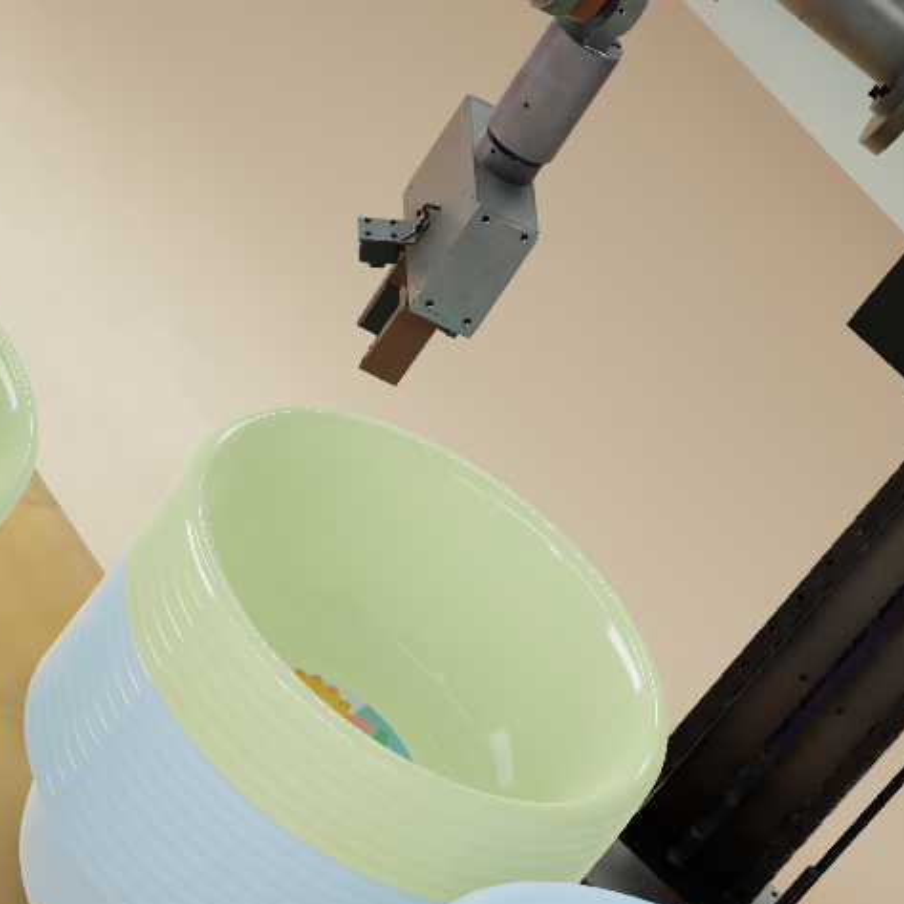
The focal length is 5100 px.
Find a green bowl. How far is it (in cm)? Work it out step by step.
Location: (379, 645)
Opposite edges: (194, 451), (649, 792)
Size in pixels = √((649 - 194)² + (792 - 451)²) = 569 px
Real size ≈ 34.5 cm
Depth = focal length · real size / size in pixels = 5100 · 34.5 / 569 = 309.2 cm
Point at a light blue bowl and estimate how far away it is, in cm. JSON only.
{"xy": [228, 813], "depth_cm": 300.9}
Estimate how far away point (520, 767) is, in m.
3.24
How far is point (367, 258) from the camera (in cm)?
316.1
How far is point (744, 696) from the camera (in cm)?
415.2
